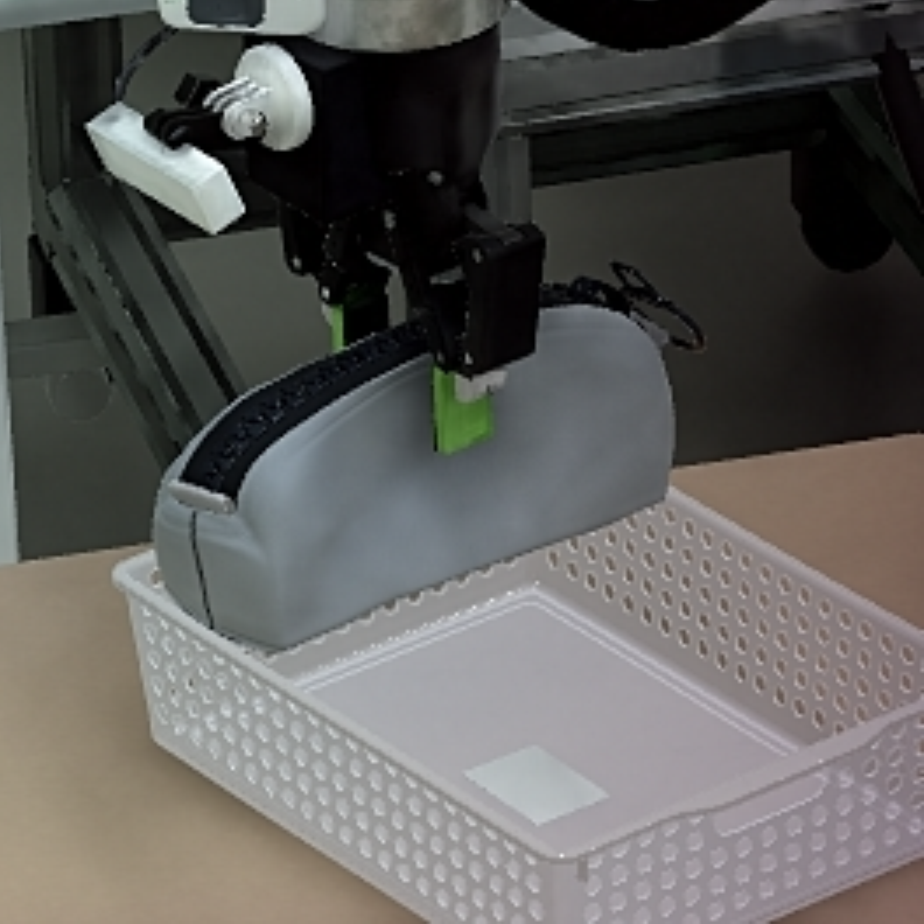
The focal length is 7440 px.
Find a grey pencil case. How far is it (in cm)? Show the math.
Position in the image: (306, 526)
Endpoints: (384, 332), (476, 570)
Size in the image = sqrt((476 - 384)^2 + (570 - 332)^2) = 255 px
Physical size ≈ 10.1 cm
Depth = focal length * physical size / size in the image = 7440 * 10.1 / 255 = 294.7 cm
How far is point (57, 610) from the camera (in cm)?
303.7
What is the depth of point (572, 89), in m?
3.934
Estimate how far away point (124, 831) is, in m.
2.875
